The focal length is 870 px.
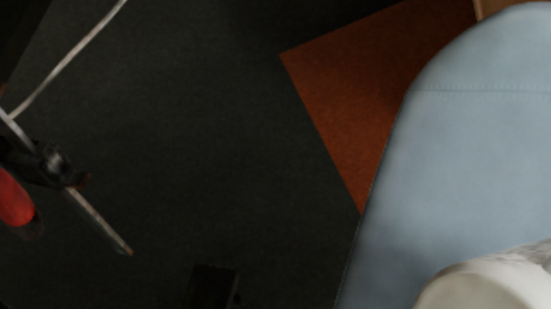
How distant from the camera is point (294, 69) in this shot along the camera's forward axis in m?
1.501

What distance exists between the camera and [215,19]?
1.618 metres

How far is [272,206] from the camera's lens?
1.353m

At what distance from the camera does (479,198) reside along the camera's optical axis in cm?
58.6

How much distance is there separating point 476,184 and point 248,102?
91.9 centimetres

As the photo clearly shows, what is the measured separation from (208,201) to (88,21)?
0.531 metres

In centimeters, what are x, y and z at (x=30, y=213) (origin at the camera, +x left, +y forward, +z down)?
(19.8, 69.4, 4.8)

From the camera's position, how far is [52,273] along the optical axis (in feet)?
4.520

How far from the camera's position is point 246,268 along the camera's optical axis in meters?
1.301

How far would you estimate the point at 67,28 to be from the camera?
170.3 centimetres

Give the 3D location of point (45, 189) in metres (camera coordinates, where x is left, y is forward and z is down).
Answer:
(0.396, 1.480, 0.061)

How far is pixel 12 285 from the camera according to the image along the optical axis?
4.535 ft

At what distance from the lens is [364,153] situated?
1.367 metres

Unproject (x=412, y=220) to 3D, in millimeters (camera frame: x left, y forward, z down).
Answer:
(-93, 593, 45)
